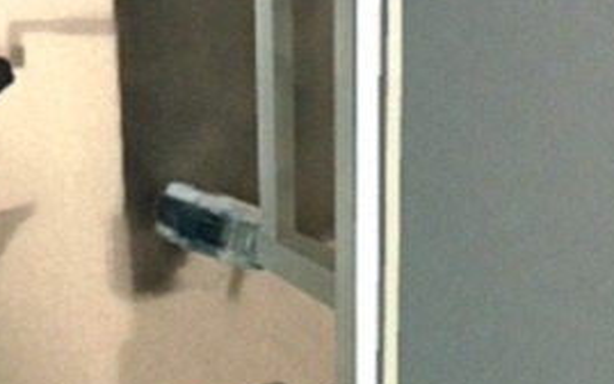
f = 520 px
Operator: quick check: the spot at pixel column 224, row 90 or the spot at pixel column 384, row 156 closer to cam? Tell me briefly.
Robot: The closer one is the spot at pixel column 384, row 156.
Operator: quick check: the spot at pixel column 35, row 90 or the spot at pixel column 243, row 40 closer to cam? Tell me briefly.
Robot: The closer one is the spot at pixel column 35, row 90.
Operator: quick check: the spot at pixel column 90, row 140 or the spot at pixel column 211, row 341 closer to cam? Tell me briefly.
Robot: The closer one is the spot at pixel column 90, row 140.
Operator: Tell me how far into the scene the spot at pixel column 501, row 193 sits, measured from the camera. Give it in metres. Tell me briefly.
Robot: I'd say 0.124 metres.
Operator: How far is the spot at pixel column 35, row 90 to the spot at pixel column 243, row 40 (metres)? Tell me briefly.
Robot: Roughly 0.291 metres in a straight line.
